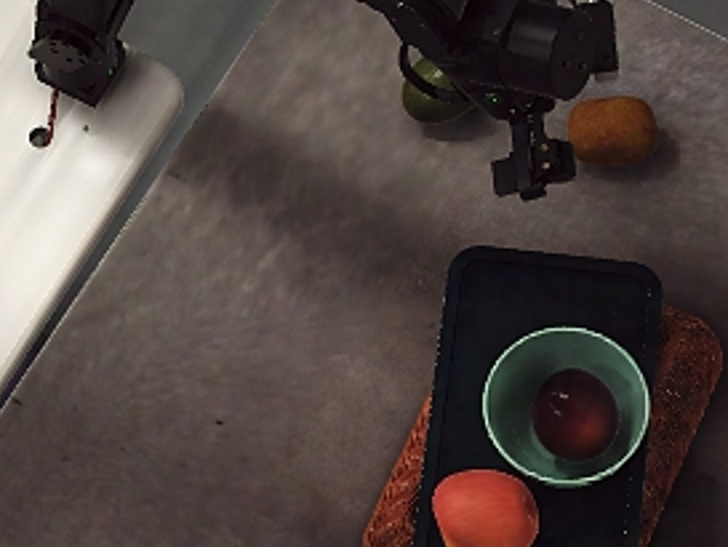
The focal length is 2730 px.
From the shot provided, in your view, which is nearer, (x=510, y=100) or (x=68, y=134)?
(x=510, y=100)

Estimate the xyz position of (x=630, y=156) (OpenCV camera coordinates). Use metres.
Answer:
(0.211, -0.093, 2.162)

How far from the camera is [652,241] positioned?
2166 millimetres

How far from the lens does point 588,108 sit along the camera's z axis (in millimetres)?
2168

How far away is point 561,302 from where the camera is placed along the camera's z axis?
2.074m

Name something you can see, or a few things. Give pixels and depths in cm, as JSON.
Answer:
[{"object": "dark red fruit", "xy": [585, 420], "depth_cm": 197.0}, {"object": "brown fruit", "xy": [625, 116], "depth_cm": 215.5}]

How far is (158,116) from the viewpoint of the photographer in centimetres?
222.0

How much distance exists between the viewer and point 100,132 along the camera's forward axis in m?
2.216

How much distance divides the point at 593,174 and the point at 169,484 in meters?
0.421

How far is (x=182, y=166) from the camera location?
7.240 ft

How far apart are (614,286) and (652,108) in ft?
0.656

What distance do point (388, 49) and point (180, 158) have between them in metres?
0.194

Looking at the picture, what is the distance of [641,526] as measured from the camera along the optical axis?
206.8 centimetres

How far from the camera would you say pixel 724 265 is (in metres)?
2.156

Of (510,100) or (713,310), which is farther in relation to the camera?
(713,310)

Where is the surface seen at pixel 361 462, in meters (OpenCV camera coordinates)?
(-0.002, 0.146, 2.107)

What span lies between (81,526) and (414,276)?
329 mm
